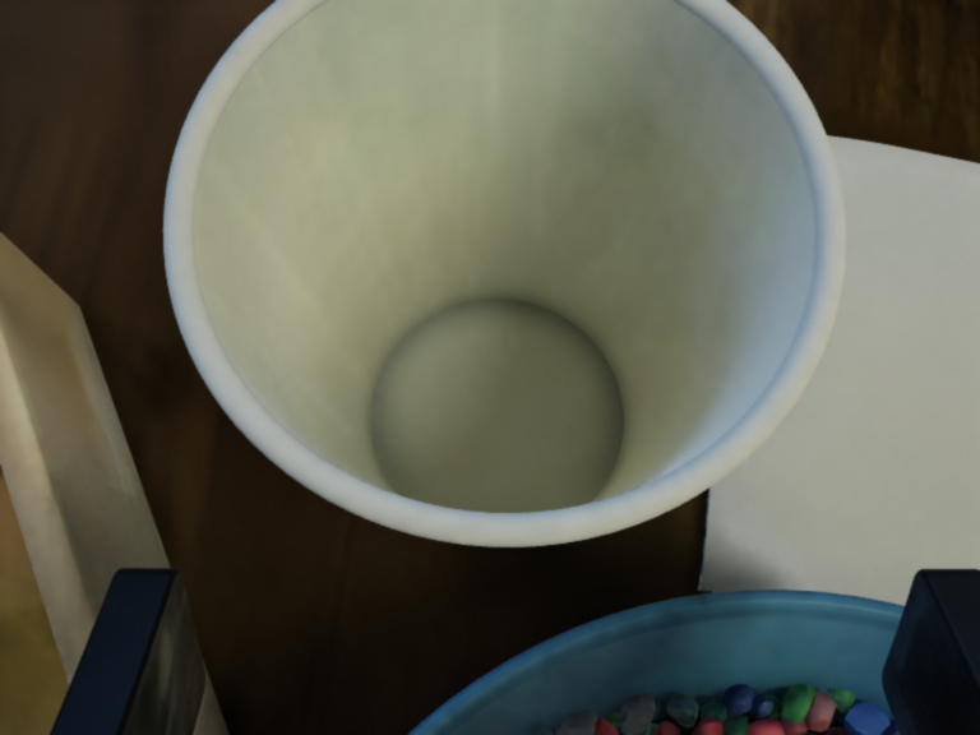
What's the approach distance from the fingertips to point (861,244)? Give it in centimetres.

12.7

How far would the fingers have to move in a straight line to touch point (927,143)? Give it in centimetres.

18.6

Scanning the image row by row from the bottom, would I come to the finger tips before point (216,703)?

no

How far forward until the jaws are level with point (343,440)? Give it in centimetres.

5.4

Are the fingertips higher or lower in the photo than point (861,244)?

lower

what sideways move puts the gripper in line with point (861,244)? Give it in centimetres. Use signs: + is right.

8.5

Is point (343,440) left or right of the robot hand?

left

